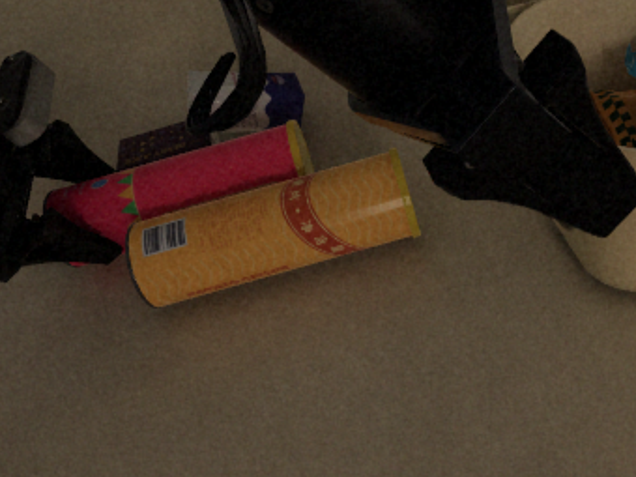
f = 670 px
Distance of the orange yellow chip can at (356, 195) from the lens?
about 480 mm

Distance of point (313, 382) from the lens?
about 464 mm

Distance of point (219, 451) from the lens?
about 452 mm

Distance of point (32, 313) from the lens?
about 587 mm

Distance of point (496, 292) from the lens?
about 467 mm

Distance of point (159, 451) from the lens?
about 465 mm

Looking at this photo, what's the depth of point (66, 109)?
about 798 mm

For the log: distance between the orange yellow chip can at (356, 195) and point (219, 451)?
about 189 mm

